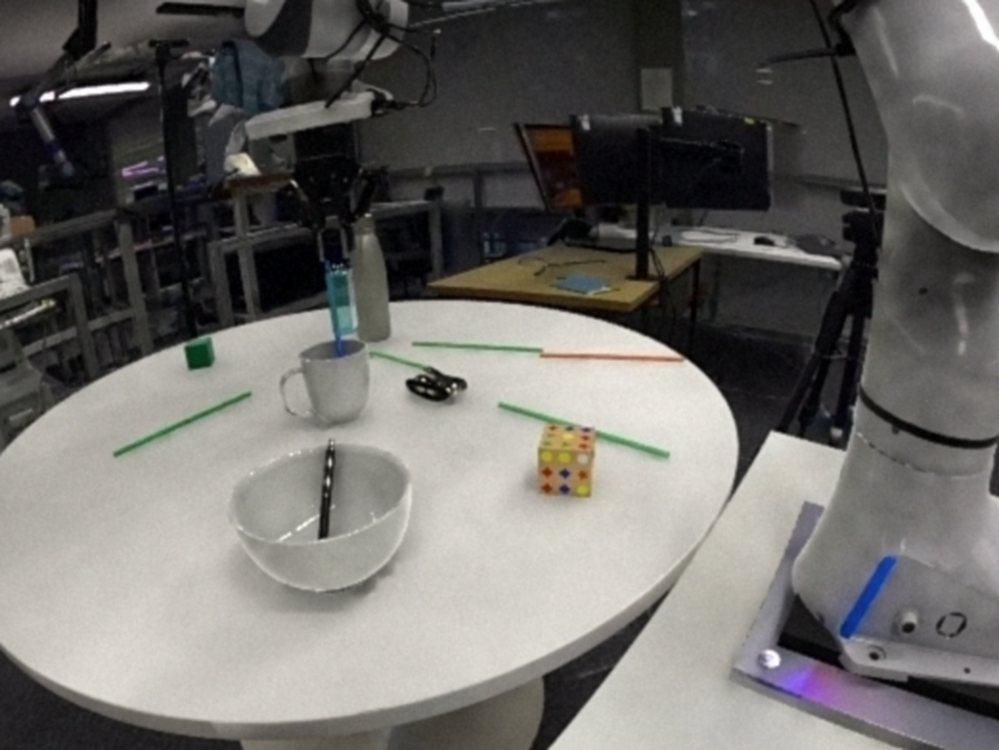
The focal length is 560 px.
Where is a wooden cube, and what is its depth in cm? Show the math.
Position in the image: (567, 473)
Opposite edges: (566, 425), (566, 495)
Span in pixels = 495 - 425 = 70 px
Physical span ≈ 7.3 cm
Depth = focal length * physical span / span in pixels = 560 * 7.3 / 70 = 58.4 cm
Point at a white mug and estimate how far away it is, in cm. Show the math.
Position in the image: (339, 398)
Opposite edges: (279, 381), (370, 381)
Span in pixels = 370 - 279 = 91 px
Physical span ≈ 12.1 cm
Depth = focal length * physical span / span in pixels = 560 * 12.1 / 91 = 74.5 cm
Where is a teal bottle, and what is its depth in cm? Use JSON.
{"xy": [339, 297], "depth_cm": 65.5}
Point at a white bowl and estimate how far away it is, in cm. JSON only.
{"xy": [282, 525], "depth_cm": 48.7}
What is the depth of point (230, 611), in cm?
41.8
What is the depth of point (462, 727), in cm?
106.9
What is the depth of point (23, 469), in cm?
64.5
